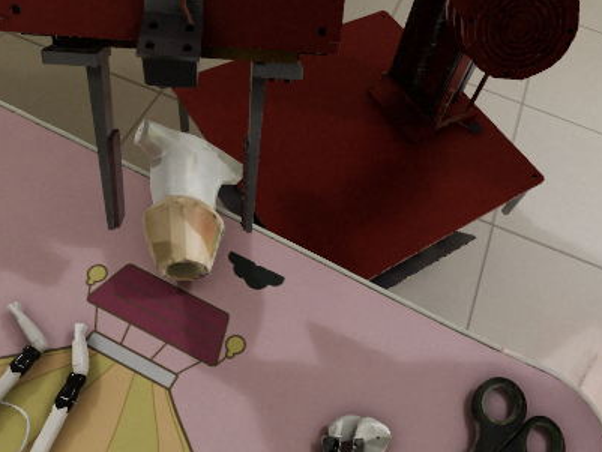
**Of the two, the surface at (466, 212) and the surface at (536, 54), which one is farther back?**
surface at (466, 212)

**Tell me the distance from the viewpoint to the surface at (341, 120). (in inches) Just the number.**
44.9

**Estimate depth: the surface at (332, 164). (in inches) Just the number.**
42.5

